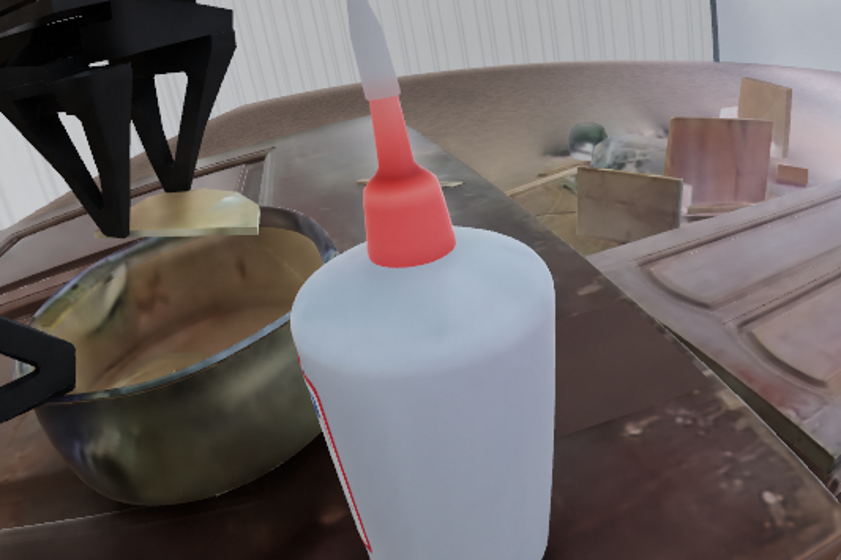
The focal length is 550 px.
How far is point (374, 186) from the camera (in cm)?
9.4
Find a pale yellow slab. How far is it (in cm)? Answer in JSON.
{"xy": [240, 218], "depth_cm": 19.6}
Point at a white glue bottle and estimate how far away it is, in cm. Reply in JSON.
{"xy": [456, 423], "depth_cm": 9.3}
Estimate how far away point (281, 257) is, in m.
0.29
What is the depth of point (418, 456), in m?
0.10
